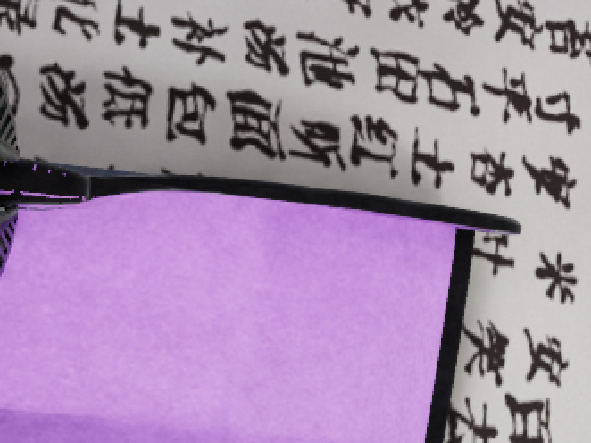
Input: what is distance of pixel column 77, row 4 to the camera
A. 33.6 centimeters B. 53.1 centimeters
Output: A.
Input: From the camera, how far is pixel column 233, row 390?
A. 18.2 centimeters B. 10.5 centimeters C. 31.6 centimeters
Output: C.
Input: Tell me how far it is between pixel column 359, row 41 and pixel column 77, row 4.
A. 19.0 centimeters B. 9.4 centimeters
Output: B.
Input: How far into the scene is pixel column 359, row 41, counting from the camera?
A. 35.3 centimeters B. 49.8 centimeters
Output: A.
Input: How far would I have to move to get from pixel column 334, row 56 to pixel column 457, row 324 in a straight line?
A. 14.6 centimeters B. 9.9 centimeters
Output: B.
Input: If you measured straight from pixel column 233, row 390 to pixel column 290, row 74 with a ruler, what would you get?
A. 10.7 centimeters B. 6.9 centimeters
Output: A.
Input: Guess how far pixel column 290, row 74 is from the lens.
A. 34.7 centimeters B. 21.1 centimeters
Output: A.
